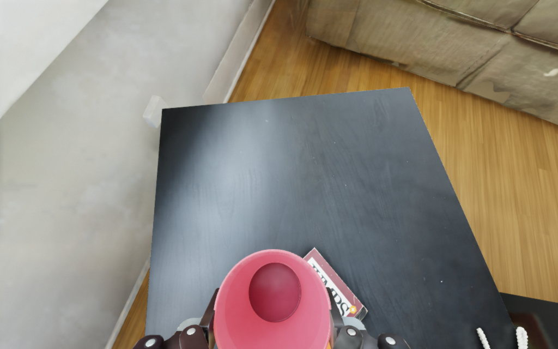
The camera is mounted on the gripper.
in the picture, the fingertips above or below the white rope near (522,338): Above.
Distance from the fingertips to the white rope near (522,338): 0.41 metres.
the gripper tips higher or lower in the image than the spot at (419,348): Higher.
